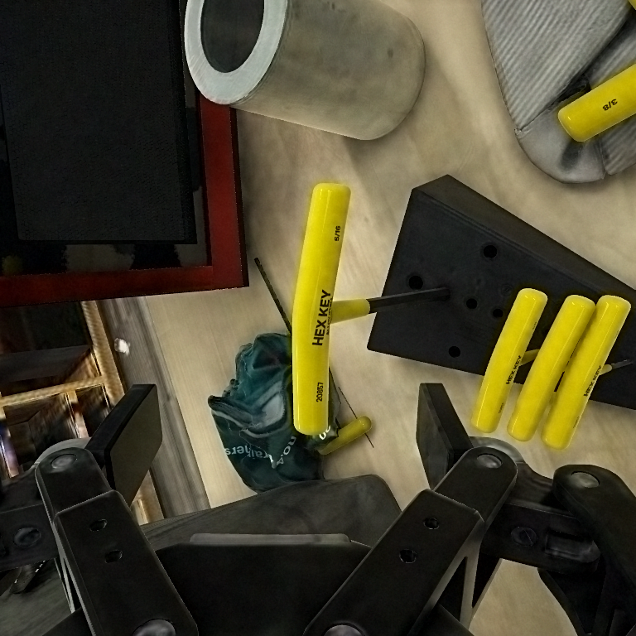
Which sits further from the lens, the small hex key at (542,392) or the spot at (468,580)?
The small hex key at (542,392) is more distant.
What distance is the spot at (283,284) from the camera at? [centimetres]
Somewhere near 52 centimetres.
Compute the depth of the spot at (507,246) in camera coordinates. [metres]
Depth: 0.33 metres.
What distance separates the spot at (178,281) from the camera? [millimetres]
Looks like 449 millimetres.
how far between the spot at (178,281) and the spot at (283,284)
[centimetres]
Best guess: 12 centimetres.
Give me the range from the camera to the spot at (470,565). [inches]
Roughly 4 inches from the viewpoint.
